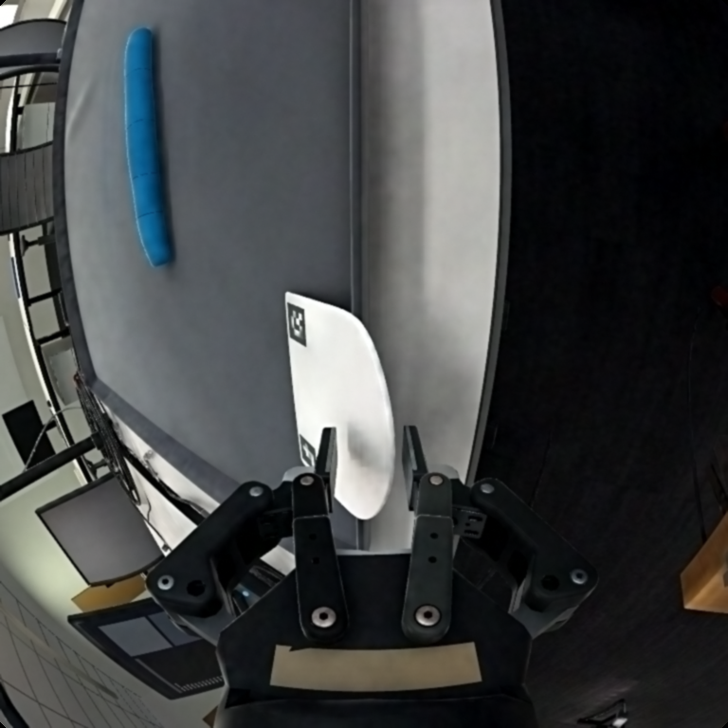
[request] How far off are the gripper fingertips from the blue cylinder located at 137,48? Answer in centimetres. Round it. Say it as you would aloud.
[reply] Thirty-seven centimetres.
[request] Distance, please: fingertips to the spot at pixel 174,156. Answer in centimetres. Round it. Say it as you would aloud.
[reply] Twenty-five centimetres.
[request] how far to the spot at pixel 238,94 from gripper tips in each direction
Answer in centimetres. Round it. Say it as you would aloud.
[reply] Eight centimetres to the left, nineteen centimetres up and seven centimetres forward.
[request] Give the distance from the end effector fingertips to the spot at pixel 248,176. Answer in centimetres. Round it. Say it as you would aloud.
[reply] Sixteen centimetres.
